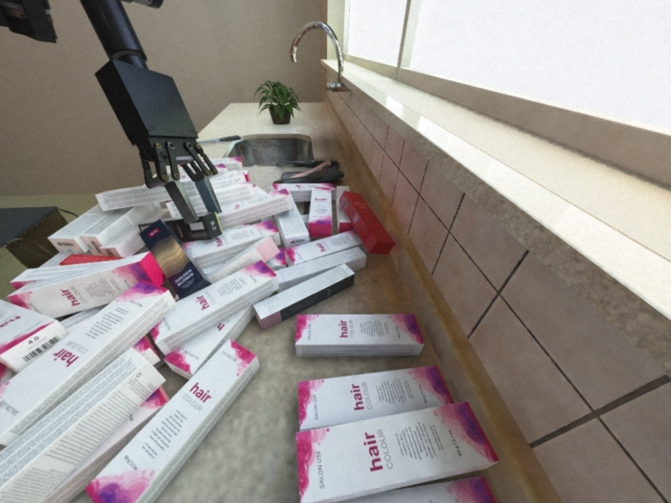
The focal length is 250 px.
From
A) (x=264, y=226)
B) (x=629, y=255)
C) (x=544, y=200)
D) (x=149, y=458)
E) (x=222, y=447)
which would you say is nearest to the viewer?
(x=629, y=255)

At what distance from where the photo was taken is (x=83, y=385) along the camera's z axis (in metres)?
0.23

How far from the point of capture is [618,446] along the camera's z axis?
161 mm

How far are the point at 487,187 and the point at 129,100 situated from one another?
43.1 cm

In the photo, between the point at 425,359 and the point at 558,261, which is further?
the point at 425,359

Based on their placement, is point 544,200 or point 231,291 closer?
point 544,200

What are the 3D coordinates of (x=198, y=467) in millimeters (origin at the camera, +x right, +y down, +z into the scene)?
(-136, 211, 239)

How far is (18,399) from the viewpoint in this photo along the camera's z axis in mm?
197

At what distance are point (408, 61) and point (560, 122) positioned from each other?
22.03 inches

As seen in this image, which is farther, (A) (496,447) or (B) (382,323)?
(B) (382,323)

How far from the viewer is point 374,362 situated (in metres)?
0.33

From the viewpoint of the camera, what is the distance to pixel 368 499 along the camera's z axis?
209mm

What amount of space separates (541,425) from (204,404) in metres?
0.31

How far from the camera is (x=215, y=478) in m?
0.23

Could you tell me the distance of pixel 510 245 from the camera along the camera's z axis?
0.23m

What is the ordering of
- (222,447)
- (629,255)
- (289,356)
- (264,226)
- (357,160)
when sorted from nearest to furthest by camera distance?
(629,255), (222,447), (289,356), (264,226), (357,160)

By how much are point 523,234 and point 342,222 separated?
347mm

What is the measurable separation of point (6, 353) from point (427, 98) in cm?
69.2

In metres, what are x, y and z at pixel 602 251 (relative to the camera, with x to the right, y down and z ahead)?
(0.142, 0.000, 0.142)

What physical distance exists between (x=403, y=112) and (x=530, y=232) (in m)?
0.32

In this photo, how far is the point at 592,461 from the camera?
0.574 feet

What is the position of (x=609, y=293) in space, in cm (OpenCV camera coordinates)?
(13.2, 2.0, 12.8)

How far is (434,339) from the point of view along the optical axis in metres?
0.34
